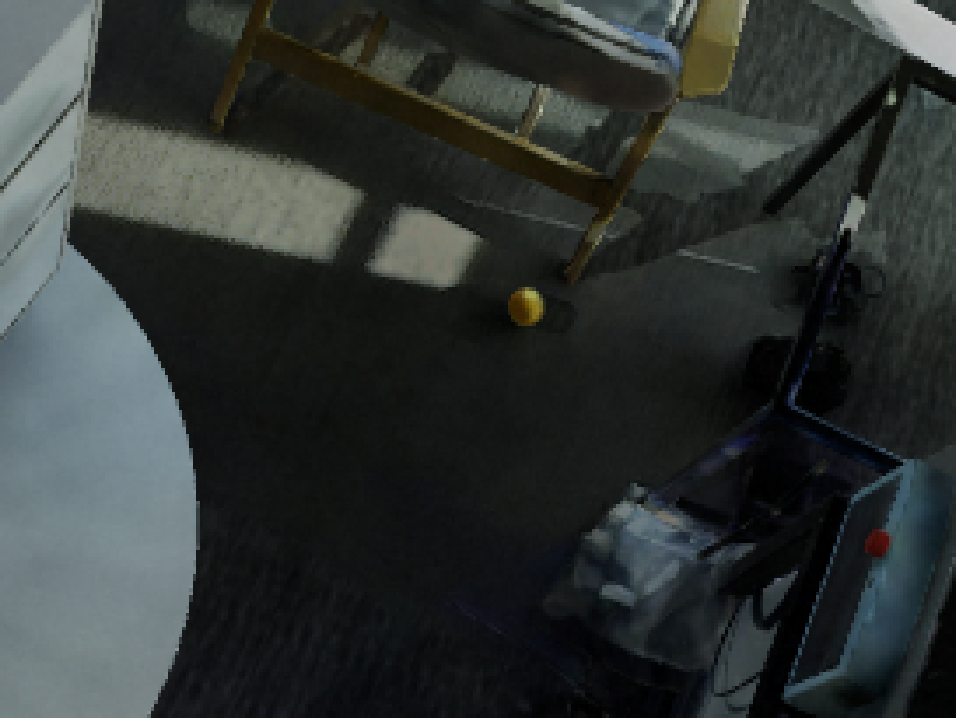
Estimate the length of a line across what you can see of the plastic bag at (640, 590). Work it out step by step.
Physical size ≈ 26.5 cm
Edge pixels: (613, 671), (665, 521)
Apparent size = √((665 - 613)² + (671 - 521)²) = 159 px
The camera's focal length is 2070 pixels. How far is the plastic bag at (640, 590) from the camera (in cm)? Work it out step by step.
Depth = focal length · physical size / apparent size = 2070 · 26.5 / 159 = 345.0 cm
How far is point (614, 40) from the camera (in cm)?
277.8
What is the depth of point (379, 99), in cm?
349.1
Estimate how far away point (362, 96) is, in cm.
349.0
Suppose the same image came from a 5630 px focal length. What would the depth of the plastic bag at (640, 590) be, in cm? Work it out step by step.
Depth = focal length · physical size / apparent size = 5630 · 26.5 / 159 = 938.3 cm
